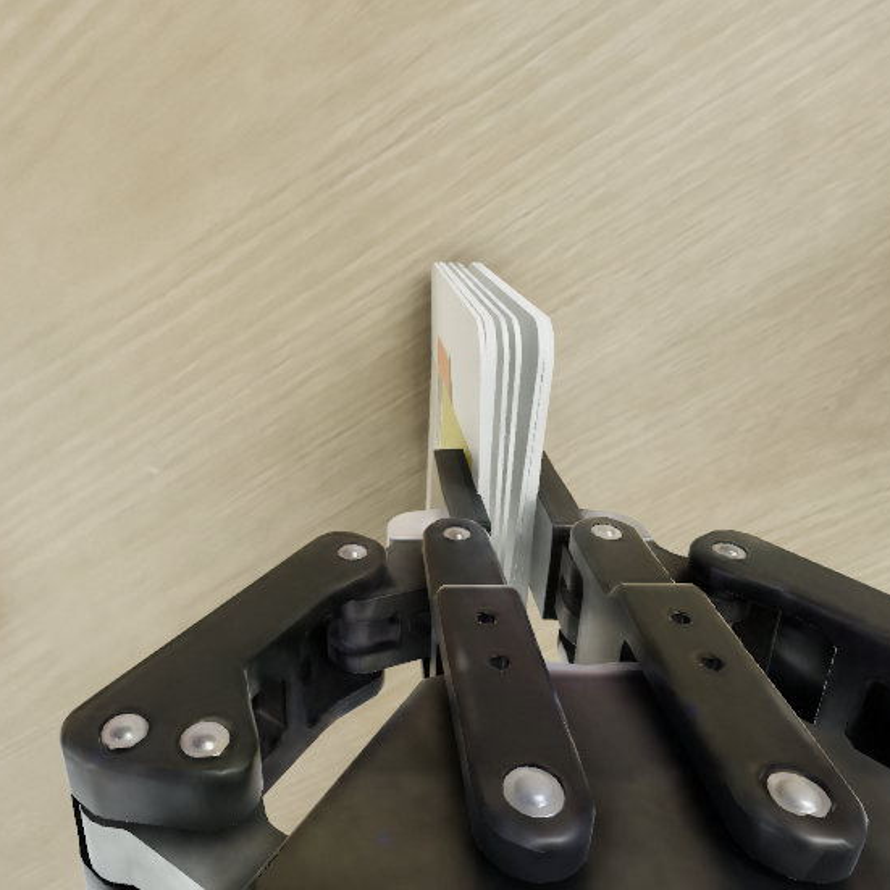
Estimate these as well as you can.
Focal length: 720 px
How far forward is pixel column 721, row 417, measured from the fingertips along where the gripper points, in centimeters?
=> 7.7
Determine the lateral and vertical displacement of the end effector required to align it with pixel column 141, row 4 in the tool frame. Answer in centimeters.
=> left by 9.3, up by 11.3
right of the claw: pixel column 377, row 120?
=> no
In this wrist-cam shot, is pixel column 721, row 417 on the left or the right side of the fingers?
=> right
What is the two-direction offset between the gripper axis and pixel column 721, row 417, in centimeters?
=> right by 9.4, down by 1.1
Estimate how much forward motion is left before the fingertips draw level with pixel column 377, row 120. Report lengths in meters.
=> 0.078
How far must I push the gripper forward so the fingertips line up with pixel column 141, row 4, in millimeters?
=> 79
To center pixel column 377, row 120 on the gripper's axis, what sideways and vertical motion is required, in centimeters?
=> left by 2.5, up by 8.3
